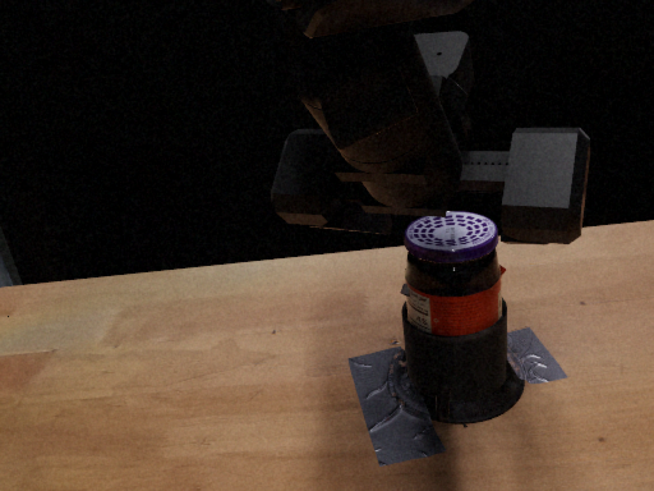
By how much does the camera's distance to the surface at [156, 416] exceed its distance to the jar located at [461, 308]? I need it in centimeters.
7.8 cm
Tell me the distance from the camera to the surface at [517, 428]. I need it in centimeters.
43.4 cm
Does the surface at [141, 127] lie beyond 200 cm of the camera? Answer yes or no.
no
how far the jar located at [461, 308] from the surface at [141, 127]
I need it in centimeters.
67.1 cm
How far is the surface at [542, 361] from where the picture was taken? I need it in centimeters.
49.4 cm
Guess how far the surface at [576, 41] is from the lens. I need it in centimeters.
83.2 cm
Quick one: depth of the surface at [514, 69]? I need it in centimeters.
86.1 cm
